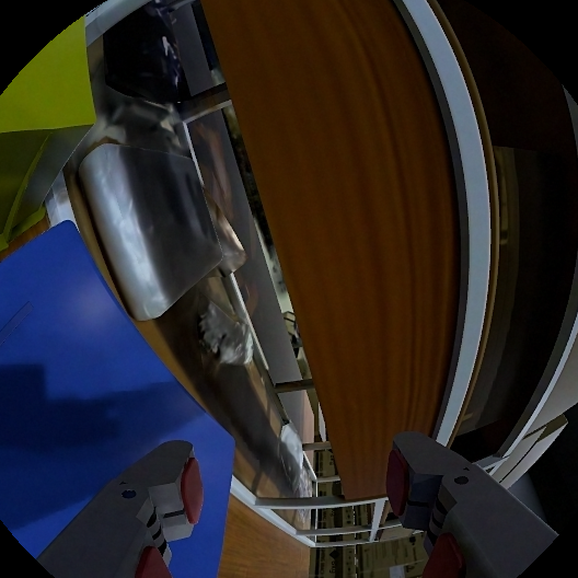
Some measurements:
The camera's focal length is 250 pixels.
Measured from the camera, the spot at <172, 173> is 344 millimeters away.
In the real scene, the crumpled plastic wrap seen at <222, 346> and the grey plastic wrapped pack seen at <176, 230> are separated by 287 millimeters, point to point.
Relative to the camera, the grey plastic wrapped pack seen at <176, 230> sits at a depth of 340 millimeters.
The z-distance from the camera to the crumpled plastic wrap seen at <222, 346> is 524 millimeters.
The spot at <133, 435> lies at roughly 117 millimeters from the camera.
